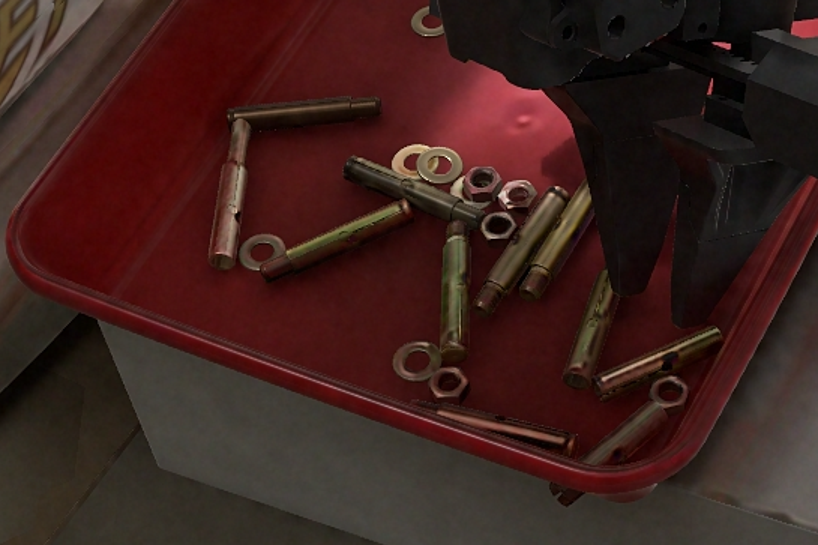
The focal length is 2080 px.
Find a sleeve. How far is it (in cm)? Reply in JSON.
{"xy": [640, 377], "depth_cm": 64.8}
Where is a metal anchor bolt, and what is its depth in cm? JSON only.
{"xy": [312, 108], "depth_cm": 73.6}
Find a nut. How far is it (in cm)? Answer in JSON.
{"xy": [683, 392], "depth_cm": 64.4}
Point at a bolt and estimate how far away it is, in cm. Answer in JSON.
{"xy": [518, 263], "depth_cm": 68.2}
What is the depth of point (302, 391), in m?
0.620
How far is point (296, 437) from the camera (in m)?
0.721
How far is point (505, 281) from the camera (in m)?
0.677
